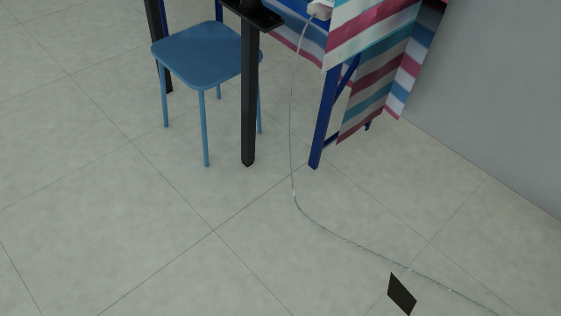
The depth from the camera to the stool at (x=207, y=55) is 1.49 meters.
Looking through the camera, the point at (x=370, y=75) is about 1.48 meters away.
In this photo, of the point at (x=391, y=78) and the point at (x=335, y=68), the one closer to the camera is the point at (x=335, y=68).
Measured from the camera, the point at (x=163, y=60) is 1.46 meters away.
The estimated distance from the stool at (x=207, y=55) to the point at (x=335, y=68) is 0.50 meters.
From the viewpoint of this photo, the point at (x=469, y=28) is 1.54 meters away.
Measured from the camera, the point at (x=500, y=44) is 1.48 meters away.
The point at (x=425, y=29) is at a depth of 1.49 meters.
